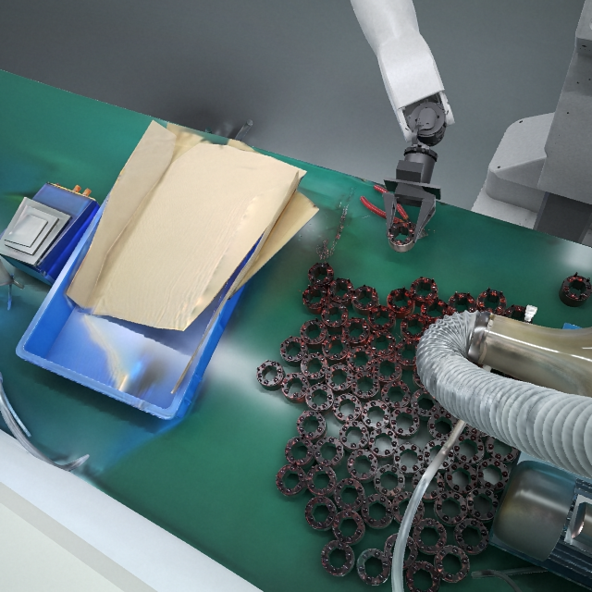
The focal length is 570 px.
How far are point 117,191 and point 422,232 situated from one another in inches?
24.90

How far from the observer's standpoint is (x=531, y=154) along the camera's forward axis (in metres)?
1.563

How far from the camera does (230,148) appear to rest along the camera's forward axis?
3.821 feet

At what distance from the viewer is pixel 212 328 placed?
1.026 meters

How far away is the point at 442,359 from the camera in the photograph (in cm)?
79.2

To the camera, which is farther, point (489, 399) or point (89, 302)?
point (89, 302)

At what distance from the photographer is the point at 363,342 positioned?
101.8cm

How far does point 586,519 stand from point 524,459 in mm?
189

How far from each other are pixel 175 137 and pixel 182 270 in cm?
33.0

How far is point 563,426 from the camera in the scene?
0.484 m

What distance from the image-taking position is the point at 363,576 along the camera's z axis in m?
0.835

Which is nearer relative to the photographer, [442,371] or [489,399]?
[489,399]

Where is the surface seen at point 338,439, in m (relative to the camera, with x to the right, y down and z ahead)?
(0.069, 0.236, 0.939)

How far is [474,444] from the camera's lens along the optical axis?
91.3 cm

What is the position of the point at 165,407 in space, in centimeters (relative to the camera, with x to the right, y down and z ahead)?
(-23.9, 20.3, 104.4)

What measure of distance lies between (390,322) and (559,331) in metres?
0.291

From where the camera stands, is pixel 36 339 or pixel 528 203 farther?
pixel 528 203
